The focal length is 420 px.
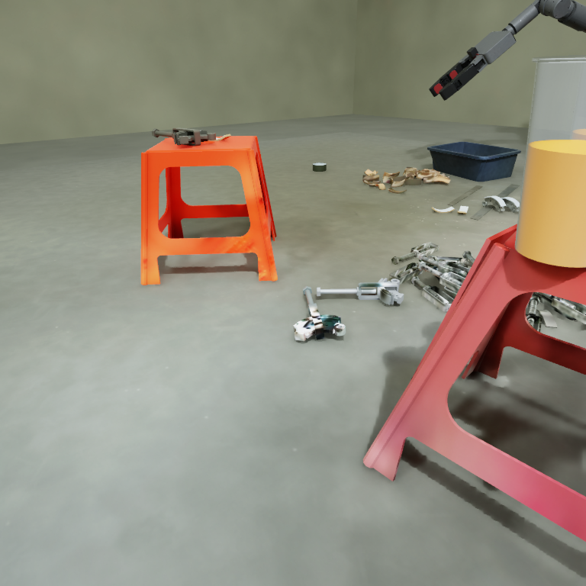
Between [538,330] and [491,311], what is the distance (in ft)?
1.306

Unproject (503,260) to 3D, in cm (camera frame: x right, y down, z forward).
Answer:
(16.6, -2.5, 33.4)

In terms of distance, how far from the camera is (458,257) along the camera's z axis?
927mm

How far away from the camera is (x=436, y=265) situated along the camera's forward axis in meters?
0.836

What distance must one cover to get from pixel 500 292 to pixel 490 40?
1.698 m

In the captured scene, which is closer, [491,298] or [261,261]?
[491,298]

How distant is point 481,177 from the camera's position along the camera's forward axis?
1.605 m

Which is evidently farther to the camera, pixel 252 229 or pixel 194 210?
pixel 194 210

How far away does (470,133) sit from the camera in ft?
9.413

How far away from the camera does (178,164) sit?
792 mm

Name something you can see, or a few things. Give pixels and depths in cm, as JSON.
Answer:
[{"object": "orange stool", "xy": [226, 155], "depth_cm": 78.9}, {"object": "dark blue crate", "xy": [488, 165], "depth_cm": 158.3}, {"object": "clamp assembly", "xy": [315, 325], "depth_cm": 65.9}]

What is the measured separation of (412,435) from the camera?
1.357 ft

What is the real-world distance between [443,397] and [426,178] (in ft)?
4.443

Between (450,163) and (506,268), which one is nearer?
(506,268)

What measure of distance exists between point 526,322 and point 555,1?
1.554 m

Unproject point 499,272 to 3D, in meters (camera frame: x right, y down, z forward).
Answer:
(0.164, -0.016, 0.337)

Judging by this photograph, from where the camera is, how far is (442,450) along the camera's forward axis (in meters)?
0.393

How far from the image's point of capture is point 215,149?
0.790 m
